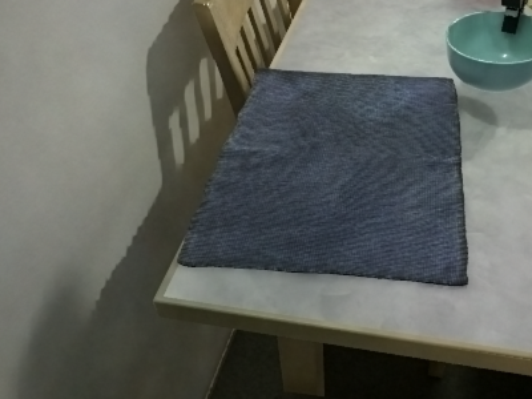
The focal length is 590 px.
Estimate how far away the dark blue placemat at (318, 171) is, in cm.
78.6
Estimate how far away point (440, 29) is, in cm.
106.8
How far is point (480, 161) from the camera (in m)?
0.805
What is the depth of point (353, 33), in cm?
106.4
